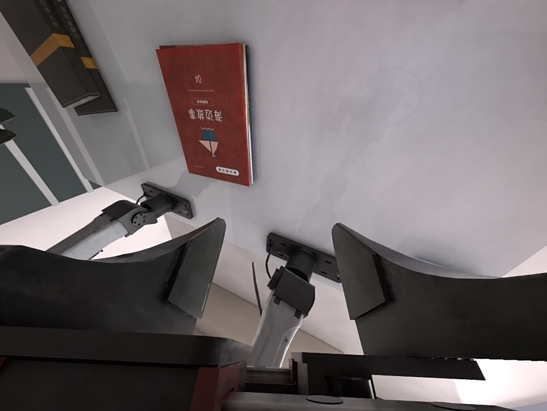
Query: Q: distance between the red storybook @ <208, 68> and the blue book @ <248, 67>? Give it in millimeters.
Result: About 64 millimeters
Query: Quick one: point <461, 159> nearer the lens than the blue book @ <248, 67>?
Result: Yes
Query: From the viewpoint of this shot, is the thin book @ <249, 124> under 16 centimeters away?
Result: No
